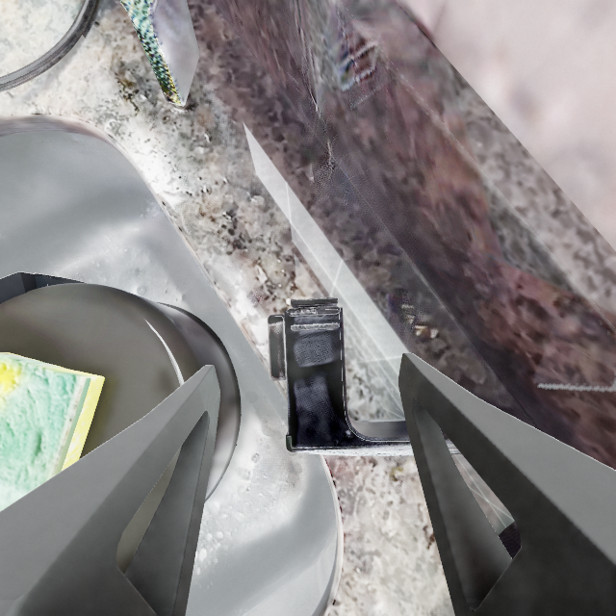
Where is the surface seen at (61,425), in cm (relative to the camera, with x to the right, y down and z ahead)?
(-15.6, 7.5, 21.3)

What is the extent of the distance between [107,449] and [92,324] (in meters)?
0.212

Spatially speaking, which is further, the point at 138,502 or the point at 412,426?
the point at 412,426

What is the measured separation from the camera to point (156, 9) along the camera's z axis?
0.209ft

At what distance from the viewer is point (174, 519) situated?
3.51 inches

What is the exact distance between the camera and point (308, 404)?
15.1 cm

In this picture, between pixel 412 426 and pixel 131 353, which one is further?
pixel 131 353

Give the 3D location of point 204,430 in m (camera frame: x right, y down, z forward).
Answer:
(-0.031, 0.037, 0.102)

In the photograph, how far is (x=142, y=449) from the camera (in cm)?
6.7

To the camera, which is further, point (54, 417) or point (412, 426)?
point (54, 417)

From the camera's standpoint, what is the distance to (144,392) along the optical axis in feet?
0.768

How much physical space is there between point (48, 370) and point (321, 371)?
18.9 centimetres

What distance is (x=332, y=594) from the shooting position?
17.6 centimetres

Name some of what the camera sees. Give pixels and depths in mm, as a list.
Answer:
- black handle (292, 343): 154 mm
- steel sink (39, 122): 230 mm

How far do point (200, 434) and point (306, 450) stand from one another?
67 millimetres

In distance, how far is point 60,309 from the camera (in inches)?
9.74

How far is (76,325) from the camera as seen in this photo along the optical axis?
245 millimetres

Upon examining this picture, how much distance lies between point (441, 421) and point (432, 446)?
1.8 centimetres
